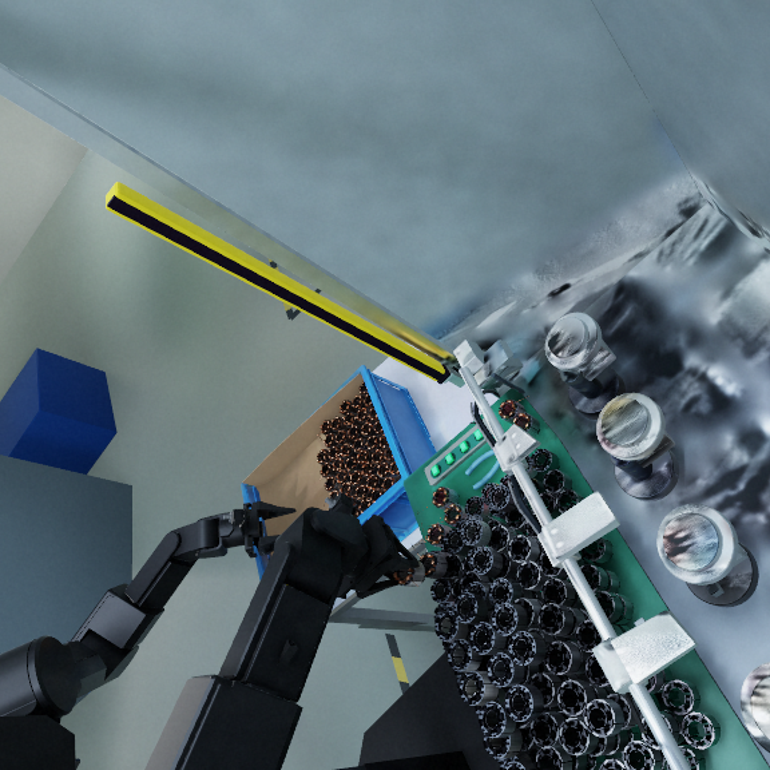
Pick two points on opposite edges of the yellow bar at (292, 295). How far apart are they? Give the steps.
Physical size ≈ 57.3 cm
Edge pixels: (108, 193), (455, 386)
Size in pixels = √((455 - 108)² + (386 - 193)²) = 397 px
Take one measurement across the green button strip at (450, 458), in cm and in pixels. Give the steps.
Physical size ≈ 11.9 cm
Edge pixels: (427, 479), (475, 438)
Size in pixels = √((475 - 427)² + (479 - 438)²) = 63 px
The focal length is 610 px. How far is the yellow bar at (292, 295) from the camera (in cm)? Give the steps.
Depth = focal length × physical size / size in pixels = 610 × 57.3 / 397 = 88.0 cm
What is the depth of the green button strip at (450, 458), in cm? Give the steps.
Depth = focal length × physical size / size in pixels = 610 × 11.9 / 63 = 115.2 cm
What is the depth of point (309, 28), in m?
0.61
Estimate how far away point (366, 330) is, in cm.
89.7
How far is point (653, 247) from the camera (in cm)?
101.4
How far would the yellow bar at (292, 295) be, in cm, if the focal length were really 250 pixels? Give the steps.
Depth = focal length × physical size / size in pixels = 250 × 57.3 / 397 = 36.1 cm
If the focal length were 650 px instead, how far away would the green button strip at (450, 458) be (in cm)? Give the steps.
Depth = focal length × physical size / size in pixels = 650 × 11.9 / 63 = 122.8 cm
